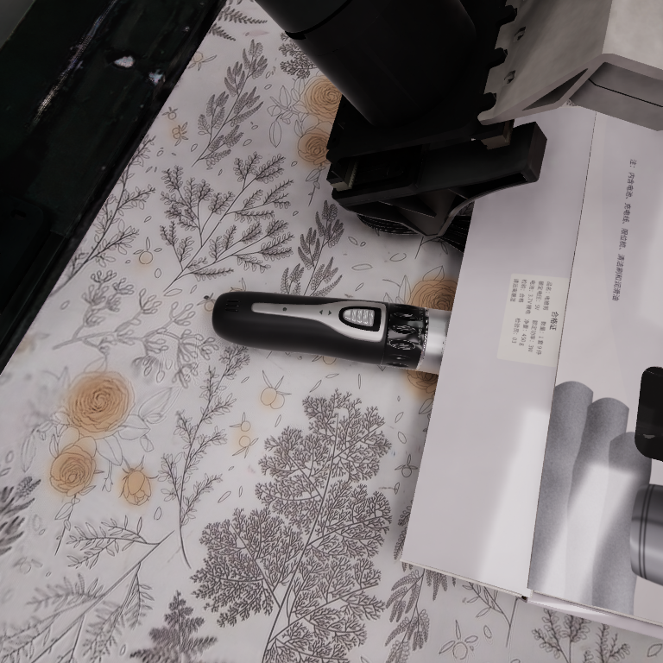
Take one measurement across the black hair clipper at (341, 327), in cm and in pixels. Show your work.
True size ~ 13.2 cm
Edge pixels: (213, 309), (445, 342)
Size in the image = sqrt((445 - 213)**2 + (342 - 309)**2) = 234 px
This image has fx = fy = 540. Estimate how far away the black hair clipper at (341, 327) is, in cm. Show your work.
Distance from the camera = focal length * true size / size in the image = 540 * 13.2 / 234 = 30.5 cm
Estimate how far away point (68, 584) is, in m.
0.30
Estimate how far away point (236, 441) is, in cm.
32.1
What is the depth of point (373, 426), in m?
0.32
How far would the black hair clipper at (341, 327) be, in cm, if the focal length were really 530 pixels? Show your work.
Distance from the camera = focal length * true size / size in the image = 530 * 13.2 / 234 = 29.9 cm
